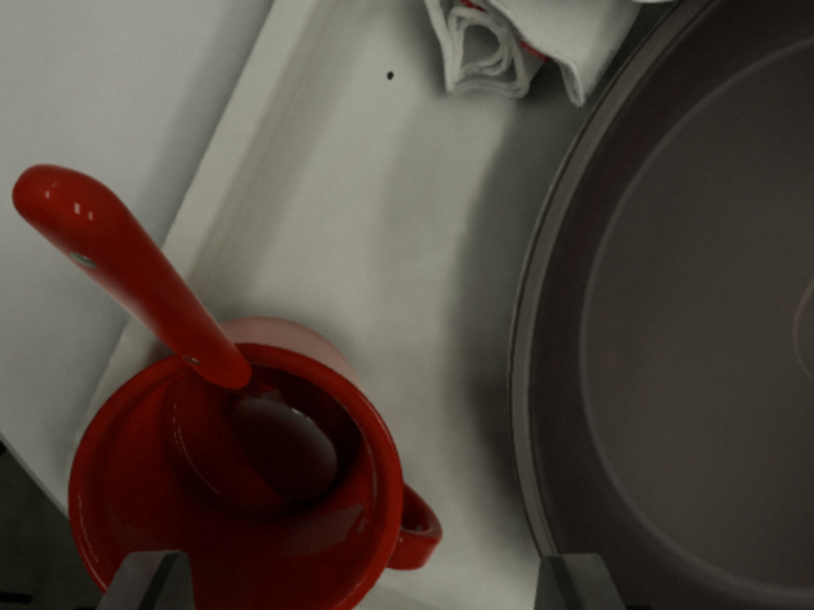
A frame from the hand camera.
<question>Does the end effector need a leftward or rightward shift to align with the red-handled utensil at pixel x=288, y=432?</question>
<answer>Left.</answer>
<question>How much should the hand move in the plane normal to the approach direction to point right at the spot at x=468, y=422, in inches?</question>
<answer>Right by 1.5 in, down by 2.6 in.</answer>
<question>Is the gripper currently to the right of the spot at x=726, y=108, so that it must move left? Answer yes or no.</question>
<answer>No.</answer>
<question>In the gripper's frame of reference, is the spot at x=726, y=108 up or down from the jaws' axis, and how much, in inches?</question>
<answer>Up by 2.0 in.</answer>
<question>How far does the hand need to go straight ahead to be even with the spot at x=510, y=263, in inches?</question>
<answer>7.1 in.</answer>
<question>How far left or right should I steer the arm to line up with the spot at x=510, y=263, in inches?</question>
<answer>Right by 2.1 in.</answer>
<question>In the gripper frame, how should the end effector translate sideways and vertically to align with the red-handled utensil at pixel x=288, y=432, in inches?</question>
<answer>Left by 1.2 in, down by 2.2 in.</answer>
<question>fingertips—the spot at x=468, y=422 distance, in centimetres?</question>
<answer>18.5 cm.</answer>
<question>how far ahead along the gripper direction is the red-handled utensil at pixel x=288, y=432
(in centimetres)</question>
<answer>14.4 cm.</answer>
